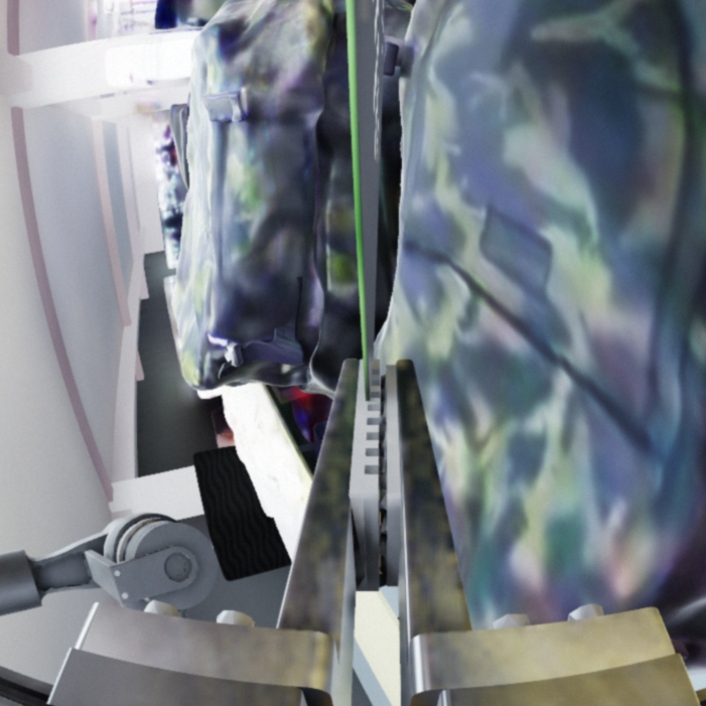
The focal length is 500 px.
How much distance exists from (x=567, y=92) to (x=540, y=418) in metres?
0.159

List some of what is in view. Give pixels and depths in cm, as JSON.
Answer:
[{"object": "backpack", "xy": [224, 302], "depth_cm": 48.0}]

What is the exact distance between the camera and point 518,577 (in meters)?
0.236

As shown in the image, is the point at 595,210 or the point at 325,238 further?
the point at 325,238

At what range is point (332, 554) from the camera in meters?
0.058

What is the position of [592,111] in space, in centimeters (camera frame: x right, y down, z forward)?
(9.7, -9.9, 17.3)

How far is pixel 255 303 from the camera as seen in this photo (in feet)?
1.554

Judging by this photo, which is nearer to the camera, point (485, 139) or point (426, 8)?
point (485, 139)

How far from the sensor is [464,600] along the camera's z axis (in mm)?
51

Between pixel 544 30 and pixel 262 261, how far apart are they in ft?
1.091

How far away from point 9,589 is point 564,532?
457 millimetres

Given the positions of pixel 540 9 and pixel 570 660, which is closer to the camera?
pixel 570 660

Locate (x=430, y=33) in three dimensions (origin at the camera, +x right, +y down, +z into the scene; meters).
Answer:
(0.049, -0.212, 0.286)

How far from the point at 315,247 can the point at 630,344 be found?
35.4 centimetres

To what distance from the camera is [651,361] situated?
0.528ft

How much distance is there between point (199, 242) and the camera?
539 millimetres

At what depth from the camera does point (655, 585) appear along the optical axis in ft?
0.493

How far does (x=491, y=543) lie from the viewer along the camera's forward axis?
0.266 meters
